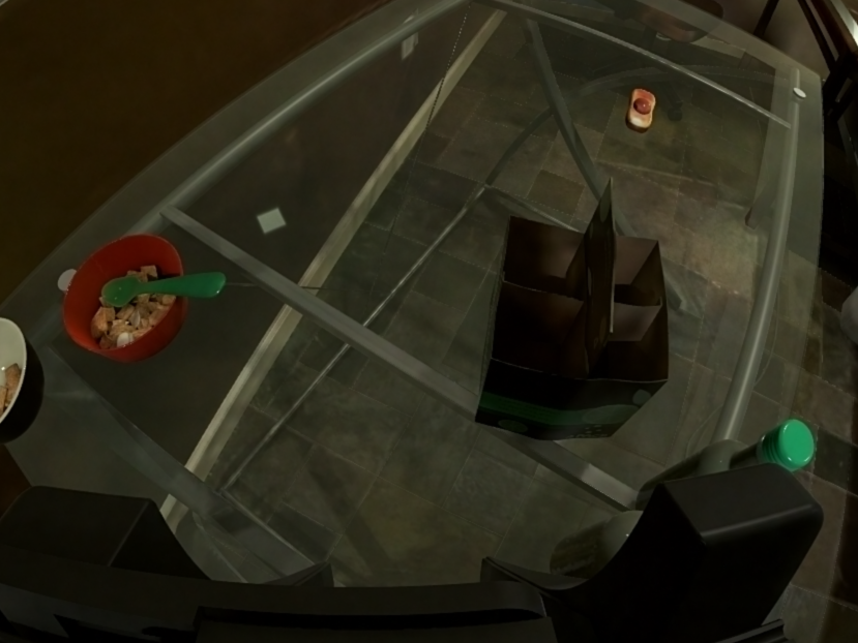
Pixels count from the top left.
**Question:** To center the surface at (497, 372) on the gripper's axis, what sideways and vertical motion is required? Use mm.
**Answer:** right 57 mm, down 11 mm

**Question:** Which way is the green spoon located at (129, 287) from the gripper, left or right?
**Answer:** left

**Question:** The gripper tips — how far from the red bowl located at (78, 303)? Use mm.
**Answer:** ~398 mm

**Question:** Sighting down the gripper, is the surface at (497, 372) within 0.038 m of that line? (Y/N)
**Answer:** N

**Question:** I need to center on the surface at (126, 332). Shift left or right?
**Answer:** left

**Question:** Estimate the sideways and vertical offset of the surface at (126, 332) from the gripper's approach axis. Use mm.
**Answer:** left 235 mm, down 35 mm

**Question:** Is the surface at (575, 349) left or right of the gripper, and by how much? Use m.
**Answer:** right 0.109 m

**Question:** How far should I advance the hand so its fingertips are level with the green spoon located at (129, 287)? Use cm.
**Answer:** ~30.2 cm

